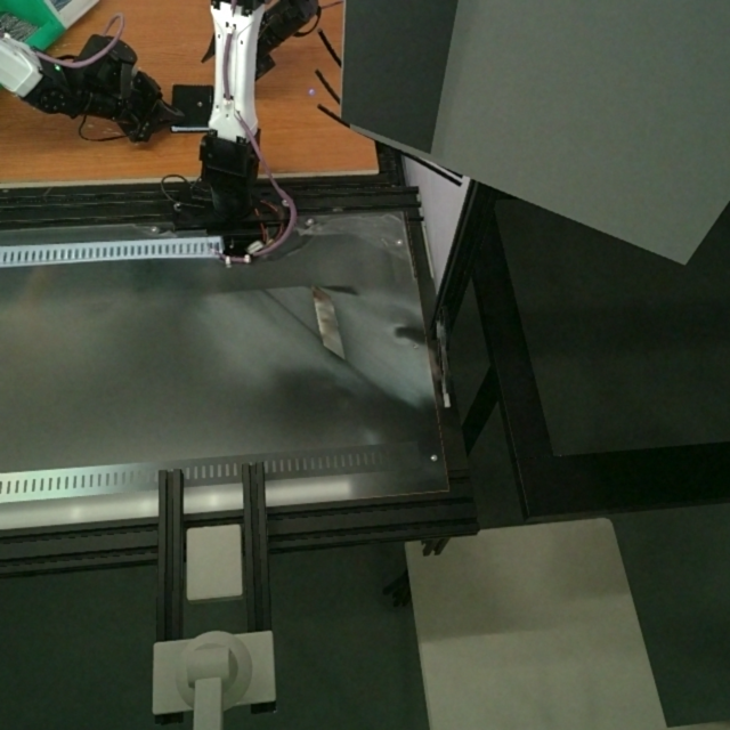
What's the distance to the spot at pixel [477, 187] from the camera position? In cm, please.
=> ~87 centimeters
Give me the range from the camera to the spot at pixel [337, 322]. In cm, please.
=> ~118 centimeters
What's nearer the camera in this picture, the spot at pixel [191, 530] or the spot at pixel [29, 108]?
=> The spot at pixel [191, 530]
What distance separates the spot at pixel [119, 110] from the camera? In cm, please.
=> ~121 centimeters
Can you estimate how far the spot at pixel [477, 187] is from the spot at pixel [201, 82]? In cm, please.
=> ~77 centimeters
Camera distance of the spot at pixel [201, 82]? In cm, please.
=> ~141 centimeters
